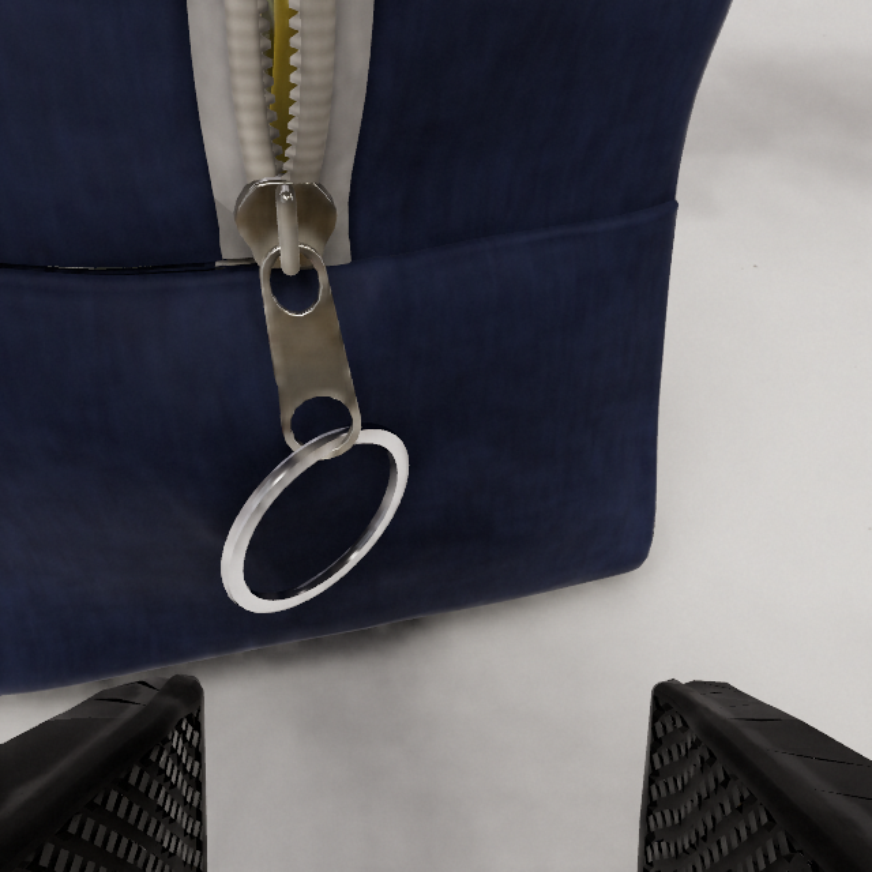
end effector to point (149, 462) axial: 1.3 inches
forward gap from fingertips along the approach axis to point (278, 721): 3.2 inches
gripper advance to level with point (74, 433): 1.3 inches
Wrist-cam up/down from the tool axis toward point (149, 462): up
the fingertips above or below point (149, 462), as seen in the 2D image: below
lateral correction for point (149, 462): left 1.3 inches
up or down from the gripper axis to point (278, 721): down
